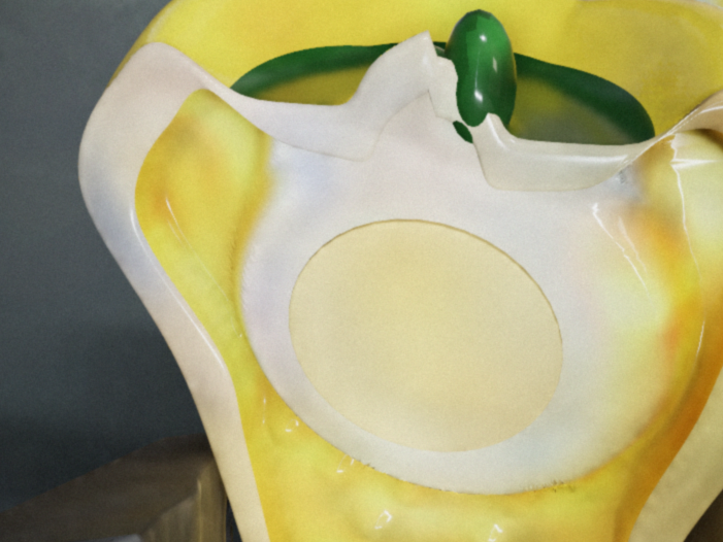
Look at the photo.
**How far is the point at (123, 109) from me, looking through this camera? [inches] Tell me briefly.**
Looks like 2.4 in.

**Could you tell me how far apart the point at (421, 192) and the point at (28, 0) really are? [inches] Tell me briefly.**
The distance is about 5.1 in.

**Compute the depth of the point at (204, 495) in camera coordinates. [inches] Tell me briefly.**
It's roughly 2.9 in from the lens.

